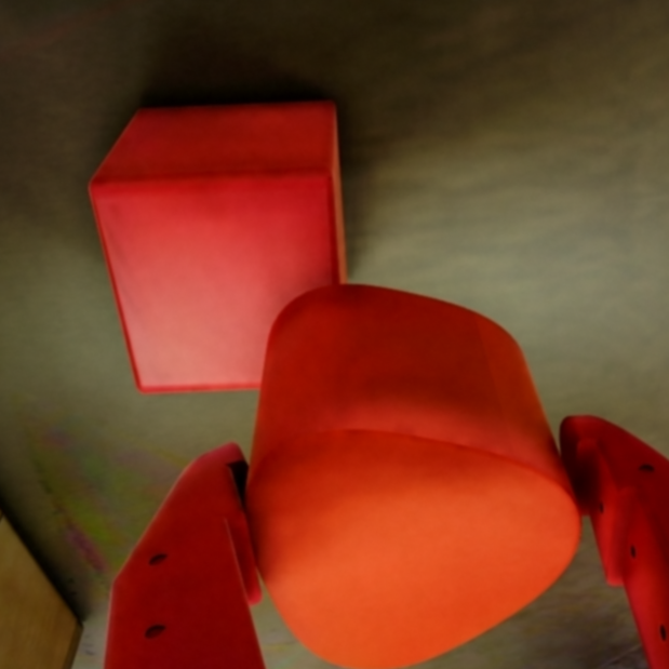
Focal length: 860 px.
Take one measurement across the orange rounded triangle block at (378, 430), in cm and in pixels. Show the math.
True size ≈ 4.8 cm
Edge pixels: (326, 285), (457, 646)
Size in pixels = sqrt((457 - 326)^2 + (646 - 285)^2) = 384 px
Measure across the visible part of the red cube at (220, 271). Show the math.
True size ≈ 5.0 cm
Edge pixels: (209, 105), (228, 390)
Size in pixels = sqrt((228 - 209)^2 + (390 - 105)^2) = 286 px
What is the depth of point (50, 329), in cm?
18.0
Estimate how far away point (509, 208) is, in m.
0.17
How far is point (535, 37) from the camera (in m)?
0.15
